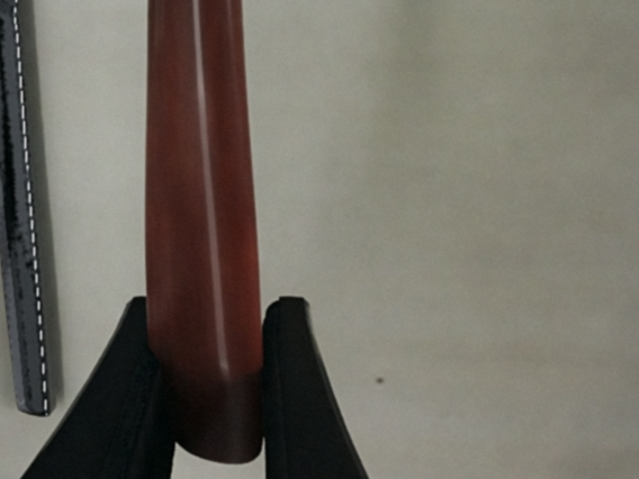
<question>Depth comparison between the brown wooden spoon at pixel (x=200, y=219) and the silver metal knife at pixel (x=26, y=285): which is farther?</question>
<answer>silver metal knife</answer>
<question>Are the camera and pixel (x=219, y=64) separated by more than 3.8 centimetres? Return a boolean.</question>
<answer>true</answer>
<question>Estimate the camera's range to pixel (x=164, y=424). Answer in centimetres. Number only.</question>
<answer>11.2</answer>
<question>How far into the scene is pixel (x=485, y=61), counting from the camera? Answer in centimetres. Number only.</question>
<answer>18.1</answer>
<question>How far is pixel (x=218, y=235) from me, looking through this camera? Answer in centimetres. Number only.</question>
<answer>9.3</answer>
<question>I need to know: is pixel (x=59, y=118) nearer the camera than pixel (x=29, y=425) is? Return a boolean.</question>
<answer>true</answer>
